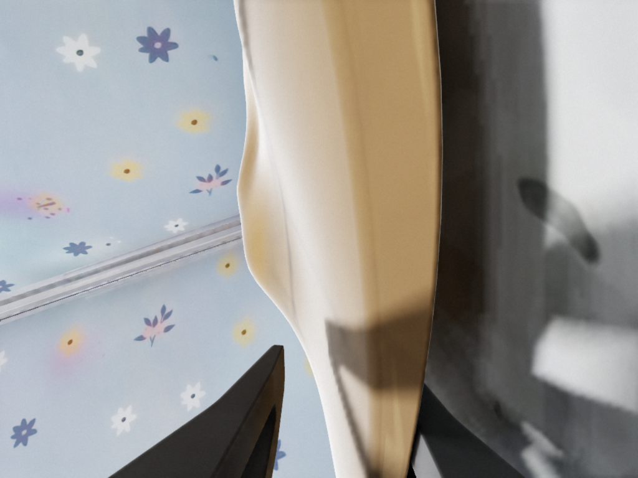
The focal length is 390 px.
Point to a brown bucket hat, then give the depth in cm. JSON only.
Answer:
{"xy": [362, 287], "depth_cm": 6.2}

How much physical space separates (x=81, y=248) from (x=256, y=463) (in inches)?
24.92

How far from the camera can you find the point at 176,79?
435 millimetres

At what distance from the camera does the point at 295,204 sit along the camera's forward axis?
0.11 meters

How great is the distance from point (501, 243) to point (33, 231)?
0.65m

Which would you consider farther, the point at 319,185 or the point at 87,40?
the point at 87,40

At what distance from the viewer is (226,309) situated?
2.072ft

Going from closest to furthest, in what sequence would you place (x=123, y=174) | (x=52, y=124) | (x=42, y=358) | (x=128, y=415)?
(x=52, y=124) < (x=123, y=174) < (x=128, y=415) < (x=42, y=358)

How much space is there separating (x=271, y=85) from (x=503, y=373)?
7.7cm

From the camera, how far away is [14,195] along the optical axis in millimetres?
490

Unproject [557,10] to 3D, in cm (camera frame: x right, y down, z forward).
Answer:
(2.4, -2.3, 4.0)

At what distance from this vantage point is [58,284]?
65.0cm

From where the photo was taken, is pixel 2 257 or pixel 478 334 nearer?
pixel 478 334

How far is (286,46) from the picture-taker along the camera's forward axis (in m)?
0.07

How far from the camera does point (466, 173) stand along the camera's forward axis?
66mm

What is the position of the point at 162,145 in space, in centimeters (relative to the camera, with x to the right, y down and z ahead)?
(-20.0, -11.9, 50.3)

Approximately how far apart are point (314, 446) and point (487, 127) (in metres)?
0.55

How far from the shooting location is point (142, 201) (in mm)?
573
